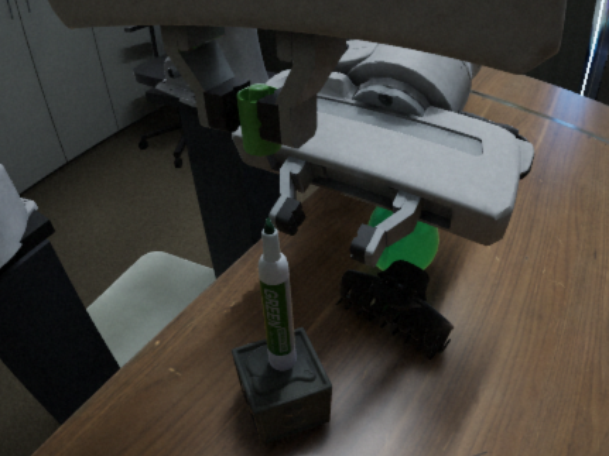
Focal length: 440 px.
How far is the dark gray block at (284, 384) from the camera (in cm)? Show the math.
Physical size: about 5.8 cm
Opposite edges: (244, 398), (324, 371)
Size in the image = sqrt((324 - 244)^2 + (398 - 371)^2) = 84 px
Depth = focal length * physical size / size in the image = 440 * 5.8 / 84 = 30.4 cm
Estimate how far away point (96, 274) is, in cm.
169.0
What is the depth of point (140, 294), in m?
1.107
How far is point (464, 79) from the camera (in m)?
0.276
